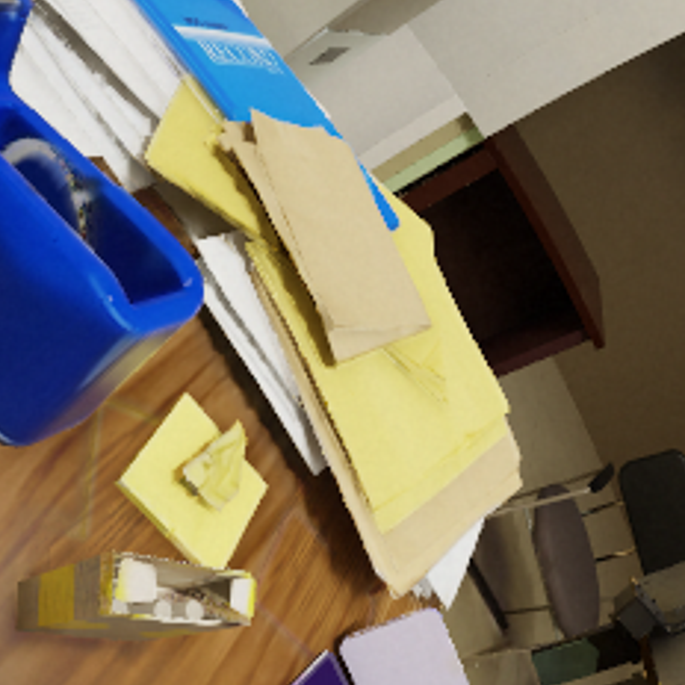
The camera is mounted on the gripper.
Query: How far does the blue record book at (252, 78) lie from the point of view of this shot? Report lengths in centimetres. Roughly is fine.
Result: Roughly 52 centimetres.
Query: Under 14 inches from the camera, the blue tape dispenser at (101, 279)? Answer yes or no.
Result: Yes.
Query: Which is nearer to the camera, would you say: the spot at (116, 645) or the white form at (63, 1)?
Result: The spot at (116, 645).
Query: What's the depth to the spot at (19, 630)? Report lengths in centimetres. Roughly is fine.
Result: Roughly 22 centimetres.
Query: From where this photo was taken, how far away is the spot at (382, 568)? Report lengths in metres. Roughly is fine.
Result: Roughly 0.39 metres.
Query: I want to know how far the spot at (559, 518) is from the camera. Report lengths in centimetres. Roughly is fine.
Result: Roughly 187 centimetres.
